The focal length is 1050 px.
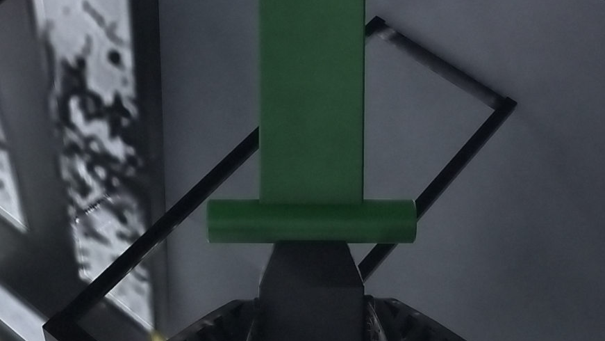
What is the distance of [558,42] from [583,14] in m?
0.088

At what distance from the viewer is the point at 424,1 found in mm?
2008

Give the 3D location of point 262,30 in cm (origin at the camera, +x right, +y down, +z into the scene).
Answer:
(-0.5, -1.8, 13.7)

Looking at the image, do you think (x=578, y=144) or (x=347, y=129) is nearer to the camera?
(x=347, y=129)

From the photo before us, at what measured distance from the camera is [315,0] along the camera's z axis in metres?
0.137

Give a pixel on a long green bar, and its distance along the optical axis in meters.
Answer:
(299, 284), 0.139 meters

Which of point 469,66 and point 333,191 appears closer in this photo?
point 333,191

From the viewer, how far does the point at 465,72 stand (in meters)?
2.064

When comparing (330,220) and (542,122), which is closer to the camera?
(330,220)

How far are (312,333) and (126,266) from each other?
1634 mm

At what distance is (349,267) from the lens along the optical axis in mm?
140

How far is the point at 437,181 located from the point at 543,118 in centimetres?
26.9

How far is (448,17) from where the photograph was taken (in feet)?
6.545

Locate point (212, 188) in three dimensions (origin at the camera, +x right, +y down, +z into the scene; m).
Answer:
(-0.159, 0.031, 1.853)

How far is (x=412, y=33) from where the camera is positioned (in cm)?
209.0

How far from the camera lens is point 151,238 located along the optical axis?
177.7 cm

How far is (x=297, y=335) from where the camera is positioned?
0.140 m
